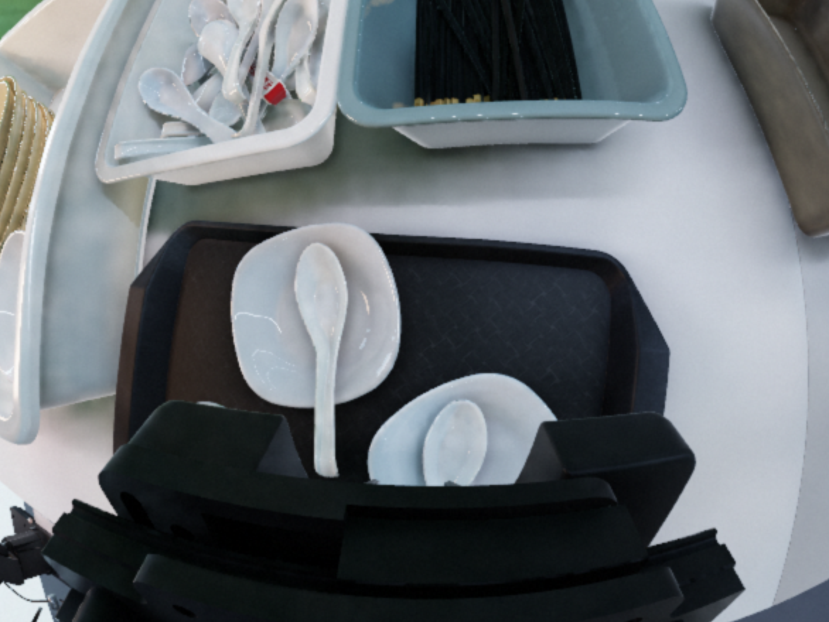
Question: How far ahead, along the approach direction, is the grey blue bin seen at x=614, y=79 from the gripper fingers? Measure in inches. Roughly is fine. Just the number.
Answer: 8

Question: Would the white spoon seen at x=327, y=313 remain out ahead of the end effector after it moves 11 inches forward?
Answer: no

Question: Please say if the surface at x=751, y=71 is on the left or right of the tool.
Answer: right

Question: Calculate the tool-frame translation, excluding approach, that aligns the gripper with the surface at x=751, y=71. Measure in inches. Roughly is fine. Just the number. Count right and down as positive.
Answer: [13, -9]

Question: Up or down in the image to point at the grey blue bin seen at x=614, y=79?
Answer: up

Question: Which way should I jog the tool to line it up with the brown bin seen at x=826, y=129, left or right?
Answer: right

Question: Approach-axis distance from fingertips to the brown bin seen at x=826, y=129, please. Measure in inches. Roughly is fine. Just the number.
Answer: 4

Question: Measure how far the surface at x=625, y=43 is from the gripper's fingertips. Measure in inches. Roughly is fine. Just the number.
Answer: 13

